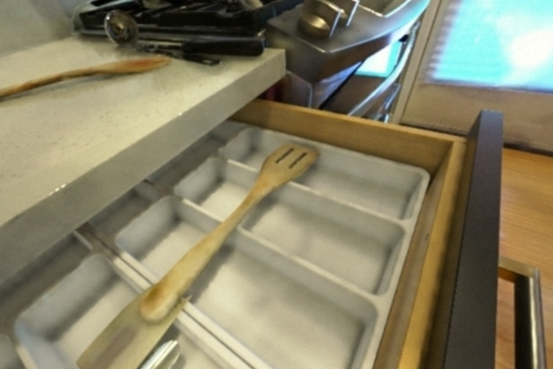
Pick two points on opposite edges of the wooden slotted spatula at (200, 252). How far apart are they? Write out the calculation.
Actual size ≈ 28.2 cm
Opposite edges: (140, 315), (302, 146)
Size in the image = √((302 - 140)² + (315 - 146)²) = 234 px
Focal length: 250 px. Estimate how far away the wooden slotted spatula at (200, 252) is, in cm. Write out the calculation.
Depth = focal length · actual size / size in the image = 250 · 28.2 / 234 = 30.1 cm
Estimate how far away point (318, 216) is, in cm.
31.8
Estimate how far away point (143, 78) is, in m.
0.332
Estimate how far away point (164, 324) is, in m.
0.206
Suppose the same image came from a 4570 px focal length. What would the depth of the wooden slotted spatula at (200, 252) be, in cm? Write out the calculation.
Depth = focal length · actual size / size in the image = 4570 · 28.2 / 234 = 550.7 cm
